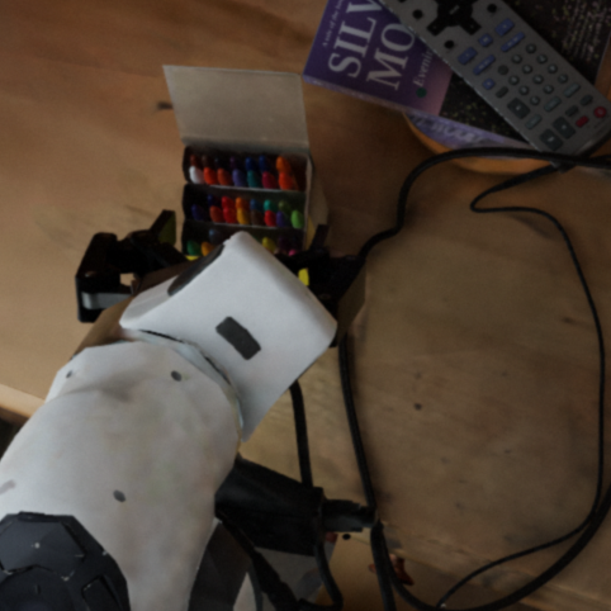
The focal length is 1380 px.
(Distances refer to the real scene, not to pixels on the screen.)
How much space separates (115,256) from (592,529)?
317 millimetres

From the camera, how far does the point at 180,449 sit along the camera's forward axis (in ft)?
1.790

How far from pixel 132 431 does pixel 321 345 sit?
0.349 feet

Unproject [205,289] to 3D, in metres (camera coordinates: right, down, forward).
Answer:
(-0.043, -0.007, 0.595)

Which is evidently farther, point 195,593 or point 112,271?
point 112,271

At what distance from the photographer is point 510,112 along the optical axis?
2.595 ft

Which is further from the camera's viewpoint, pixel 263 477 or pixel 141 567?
pixel 263 477

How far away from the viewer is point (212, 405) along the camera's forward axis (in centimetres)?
58.6

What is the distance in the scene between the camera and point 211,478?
0.562 meters

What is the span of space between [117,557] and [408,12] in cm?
42.7

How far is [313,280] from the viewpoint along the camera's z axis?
0.750 metres

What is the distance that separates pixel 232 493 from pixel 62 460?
0.560ft

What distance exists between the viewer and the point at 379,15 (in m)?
0.818

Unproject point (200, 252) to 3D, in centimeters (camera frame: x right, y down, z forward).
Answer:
(-6.1, -3.1, 80.1)

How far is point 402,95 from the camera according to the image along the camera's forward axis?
0.812m

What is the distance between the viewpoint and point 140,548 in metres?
0.502

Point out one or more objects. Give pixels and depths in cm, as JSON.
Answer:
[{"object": "thin black mouse cable", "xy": [511, 184], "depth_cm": 86.2}]

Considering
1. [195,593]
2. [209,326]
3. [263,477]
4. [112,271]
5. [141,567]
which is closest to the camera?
[141,567]
